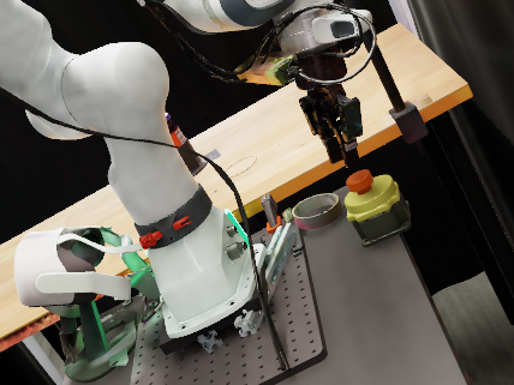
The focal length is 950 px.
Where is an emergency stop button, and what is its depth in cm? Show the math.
Location: (374, 200)
Opposite edges: (358, 171), (391, 236)
Size in pixels = √((391 − 358)² + (236 − 171)²) = 73 px
Actual size ≈ 10.9 cm
Distance from the camera = focal length × actual size / size in pixels = 950 × 10.9 / 73 = 141.8 cm
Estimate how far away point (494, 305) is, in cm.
269.9
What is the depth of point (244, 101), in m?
2.579
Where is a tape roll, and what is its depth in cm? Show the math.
Location: (306, 224)
Opposite edges: (295, 222), (339, 200)
Size in pixels = √((339 − 295)² + (222 − 200)²) = 49 px
Actual size ≈ 8.1 cm
Distance from the camera = focal length × actual size / size in pixels = 950 × 8.1 / 49 = 157.0 cm
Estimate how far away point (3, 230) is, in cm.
264.1
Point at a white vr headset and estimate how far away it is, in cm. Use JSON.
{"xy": [69, 262], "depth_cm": 144.7}
